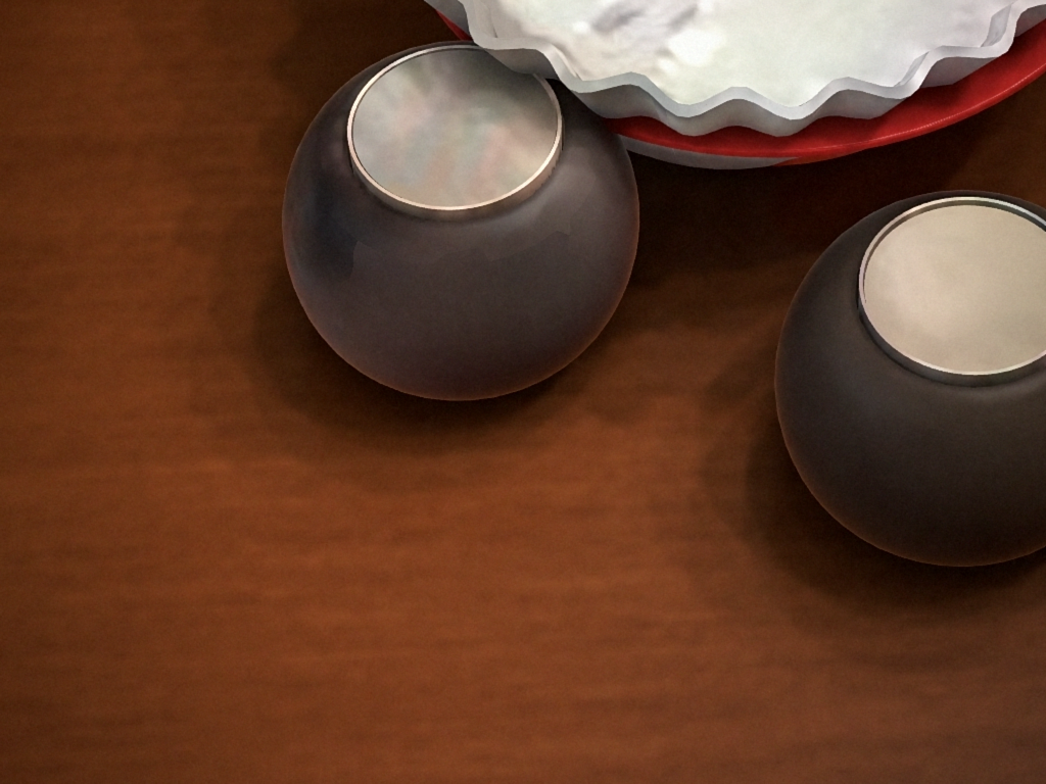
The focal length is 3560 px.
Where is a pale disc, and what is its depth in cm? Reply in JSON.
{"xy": [405, 138], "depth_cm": 67.4}
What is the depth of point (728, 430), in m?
0.699
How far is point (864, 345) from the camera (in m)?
0.643
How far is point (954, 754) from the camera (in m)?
0.655
